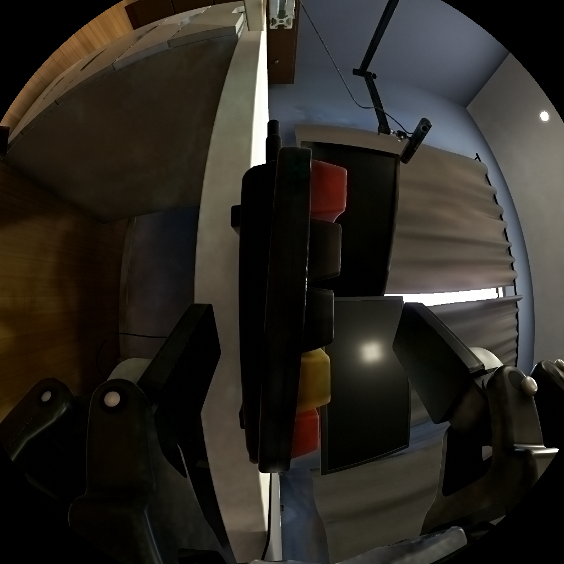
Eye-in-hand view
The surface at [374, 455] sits 20.9 in from the camera.
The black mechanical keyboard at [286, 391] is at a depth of 2.1 in.
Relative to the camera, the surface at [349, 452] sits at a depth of 20.7 in.
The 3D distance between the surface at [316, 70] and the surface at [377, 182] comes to 55.2 in.
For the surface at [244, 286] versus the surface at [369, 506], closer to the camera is the surface at [244, 286].
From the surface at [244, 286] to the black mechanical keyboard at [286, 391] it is 1.2 in.
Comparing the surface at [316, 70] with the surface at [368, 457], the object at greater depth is the surface at [316, 70].
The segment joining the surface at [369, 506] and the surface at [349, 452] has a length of 11.1 in.
